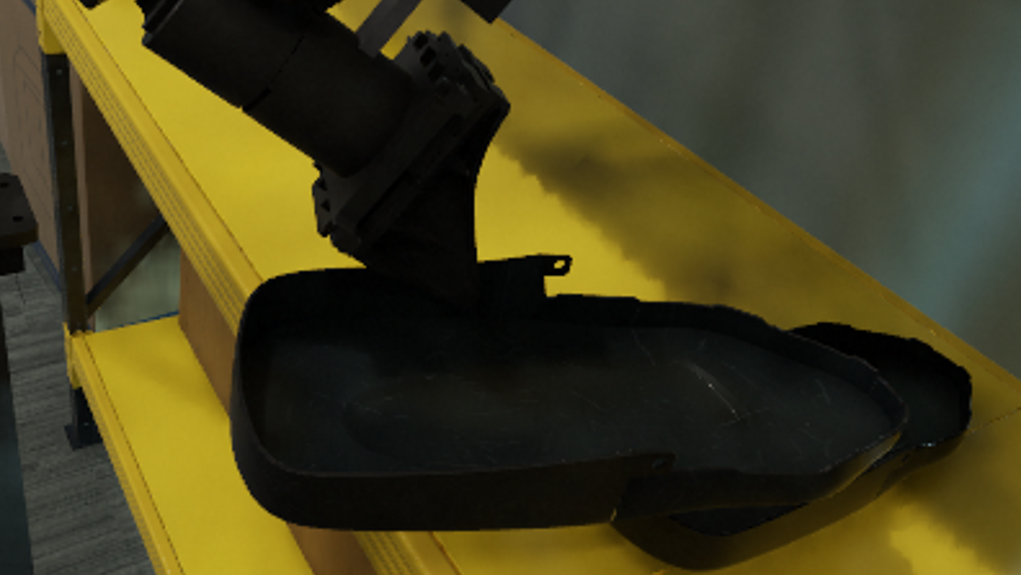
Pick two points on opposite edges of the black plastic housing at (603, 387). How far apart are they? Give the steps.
Physical span ≈ 32.6 cm
Edges: (229, 405), (878, 374)
Span in pixels = √((878 − 229)² + (405 − 374)²) = 650 px
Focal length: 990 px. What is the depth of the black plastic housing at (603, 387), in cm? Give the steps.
Distance = focal length × physical span / span in pixels = 990 × 32.6 / 650 = 49.7 cm
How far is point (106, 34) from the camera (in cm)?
102.1
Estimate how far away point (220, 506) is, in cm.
120.8
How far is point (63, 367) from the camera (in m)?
1.689
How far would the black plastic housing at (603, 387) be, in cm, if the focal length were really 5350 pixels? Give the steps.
Distance = focal length × physical span / span in pixels = 5350 × 32.6 / 650 = 268.3 cm
